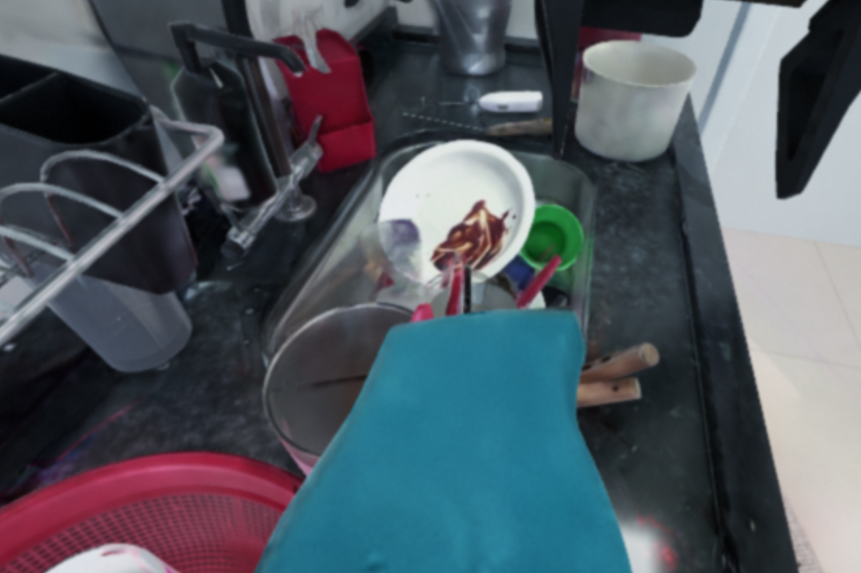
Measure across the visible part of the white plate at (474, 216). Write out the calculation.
Real size: about 22.4 cm
Edge pixels: (379, 214), (534, 214)
Size in the image = 534 - 379 = 155 px
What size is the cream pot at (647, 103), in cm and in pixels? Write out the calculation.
Real size: about 13.9 cm
Edge pixels: (580, 95), (682, 107)
Size in the image = sqrt((682 - 580)^2 + (107 - 95)^2) = 103 px
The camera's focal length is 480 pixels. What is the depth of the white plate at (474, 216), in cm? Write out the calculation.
Distance = focal length * real size / size in the image = 480 * 22.4 / 155 = 69.4 cm
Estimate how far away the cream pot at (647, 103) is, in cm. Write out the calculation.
Distance = focal length * real size / size in the image = 480 * 13.9 / 103 = 64.8 cm
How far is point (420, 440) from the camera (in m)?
0.122
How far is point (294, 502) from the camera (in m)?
0.110
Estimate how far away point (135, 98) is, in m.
0.229
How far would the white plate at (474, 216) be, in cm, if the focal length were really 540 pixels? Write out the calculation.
Distance = focal length * real size / size in the image = 540 * 22.4 / 155 = 78.0 cm
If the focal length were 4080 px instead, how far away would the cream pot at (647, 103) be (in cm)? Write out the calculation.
Distance = focal length * real size / size in the image = 4080 * 13.9 / 103 = 550.6 cm
